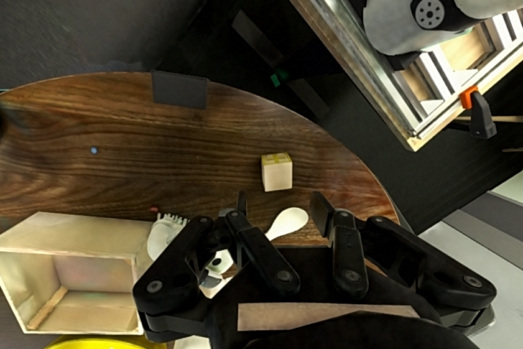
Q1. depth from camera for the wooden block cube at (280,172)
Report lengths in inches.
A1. 8.2 in.

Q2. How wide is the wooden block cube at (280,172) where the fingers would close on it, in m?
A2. 0.032 m.

